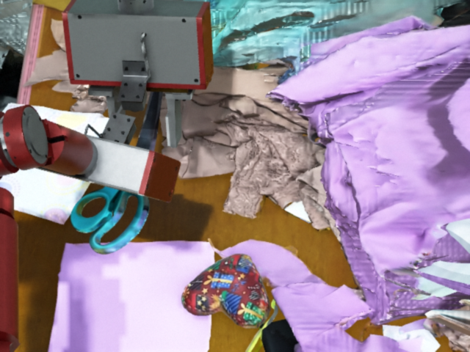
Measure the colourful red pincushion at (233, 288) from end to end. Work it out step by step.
True span ≈ 8.4 cm
Edge pixels: (194, 278), (267, 297)
Span in pixels = √((267 − 194)² + (297 − 278)²) = 75 px
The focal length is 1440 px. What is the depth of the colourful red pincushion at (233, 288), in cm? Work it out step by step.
Distance = focal length × true span / span in pixels = 1440 × 8.4 / 75 = 161.3 cm
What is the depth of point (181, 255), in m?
1.627
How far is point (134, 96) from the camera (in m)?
1.504
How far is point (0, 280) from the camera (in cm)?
121.0
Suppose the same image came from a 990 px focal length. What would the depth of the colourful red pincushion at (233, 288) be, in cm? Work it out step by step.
Distance = focal length × true span / span in pixels = 990 × 8.4 / 75 = 110.9 cm
